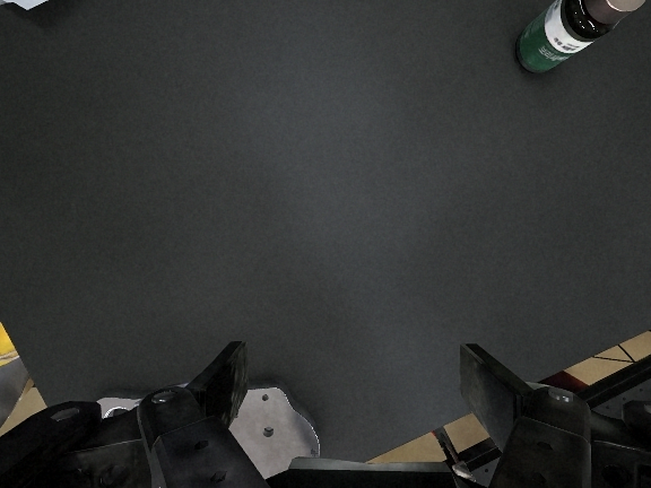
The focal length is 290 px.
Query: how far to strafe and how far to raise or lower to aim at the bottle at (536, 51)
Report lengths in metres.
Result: 0.238 metres to the right; 0.281 metres up
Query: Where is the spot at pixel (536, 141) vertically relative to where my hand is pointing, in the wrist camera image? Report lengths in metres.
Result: 0.182 metres up
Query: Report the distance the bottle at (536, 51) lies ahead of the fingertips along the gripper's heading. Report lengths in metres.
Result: About 0.243 metres
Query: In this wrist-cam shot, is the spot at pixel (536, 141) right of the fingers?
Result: Yep
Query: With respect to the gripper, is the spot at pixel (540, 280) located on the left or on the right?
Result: Right
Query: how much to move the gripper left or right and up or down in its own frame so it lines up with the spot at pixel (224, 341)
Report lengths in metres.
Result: 0.157 metres to the left; 0.086 metres down
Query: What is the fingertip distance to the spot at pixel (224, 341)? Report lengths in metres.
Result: About 0.305 metres
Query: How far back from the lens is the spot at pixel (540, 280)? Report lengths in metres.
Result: About 0.426 metres
